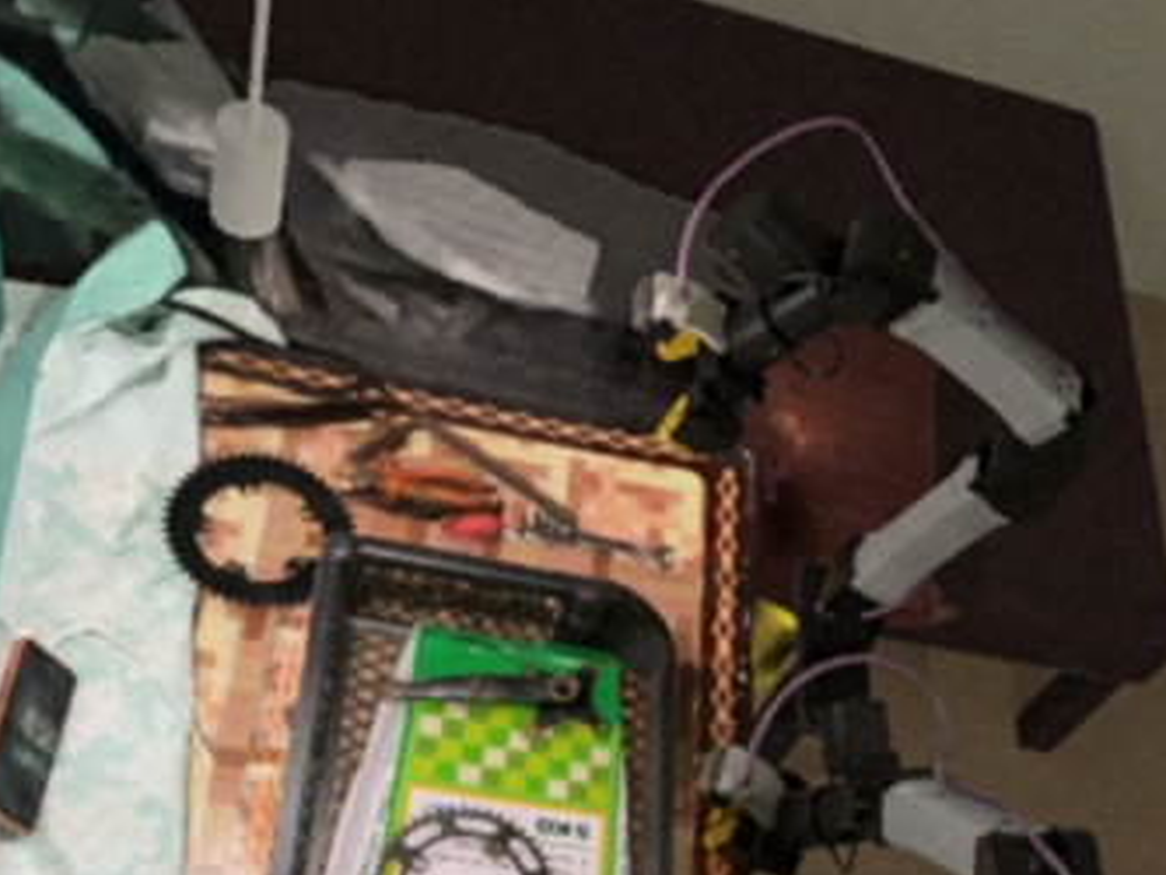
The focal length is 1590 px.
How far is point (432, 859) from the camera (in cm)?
145.3
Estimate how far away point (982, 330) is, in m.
1.298
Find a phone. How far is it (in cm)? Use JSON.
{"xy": [33, 673], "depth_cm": 137.7}
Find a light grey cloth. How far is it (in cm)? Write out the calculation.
Position in the image: (372, 194)
Opposite edges: (340, 185), (593, 269)
Size in pixels = sqrt((593 - 340)**2 + (269 - 185)**2) = 267 px
True size ~ 32.7 cm
Depth = focal length * true size / size in pixels = 1590 * 32.7 / 267 = 194.7 cm
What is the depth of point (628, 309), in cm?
205.3
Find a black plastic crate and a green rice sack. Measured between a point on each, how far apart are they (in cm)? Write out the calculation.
Black plastic crate: pixel (653, 656), depth ~ 159.4 cm
Green rice sack: pixel (540, 775), depth ~ 152.9 cm
Difference across the image ~ 15.5 cm
Depth difference = 159.4 - 152.9 = 6.5 cm
Total distance = sqrt(difference across the image**2 + depth difference**2) = sqrt(15.5**2 + 6.5**2) = 16.8 cm
